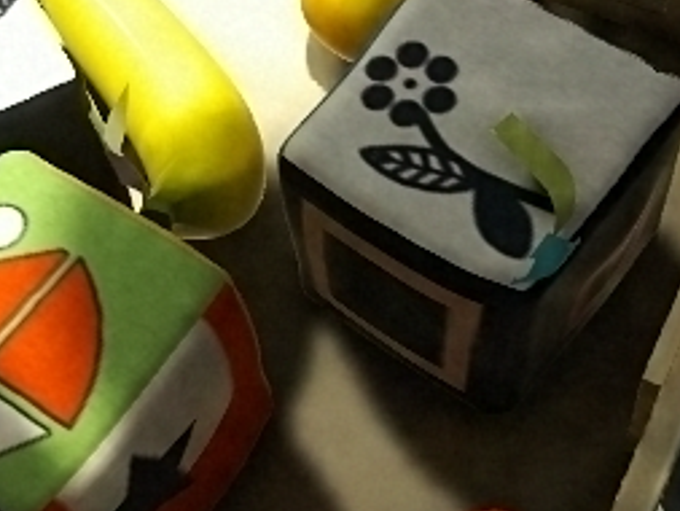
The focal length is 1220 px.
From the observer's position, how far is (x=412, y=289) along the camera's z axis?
0.999 feet

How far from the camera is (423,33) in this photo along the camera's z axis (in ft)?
1.05

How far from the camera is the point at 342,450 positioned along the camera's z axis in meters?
0.35

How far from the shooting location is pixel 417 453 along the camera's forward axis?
347 mm

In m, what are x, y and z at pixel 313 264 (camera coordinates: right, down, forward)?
(-0.007, 0.002, 0.341)

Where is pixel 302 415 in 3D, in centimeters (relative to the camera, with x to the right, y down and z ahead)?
(-1.1, 4.6, 35.7)

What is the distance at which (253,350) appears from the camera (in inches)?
12.67

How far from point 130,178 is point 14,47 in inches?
2.02

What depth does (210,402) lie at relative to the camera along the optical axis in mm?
309

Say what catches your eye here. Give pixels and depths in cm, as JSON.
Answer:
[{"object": "patterned block", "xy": [463, 133], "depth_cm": 30.4}]

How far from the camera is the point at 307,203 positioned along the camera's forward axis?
1.024 ft

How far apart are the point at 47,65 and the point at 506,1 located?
12.5cm

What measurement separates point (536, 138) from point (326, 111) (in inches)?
2.18

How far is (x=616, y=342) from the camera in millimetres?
358
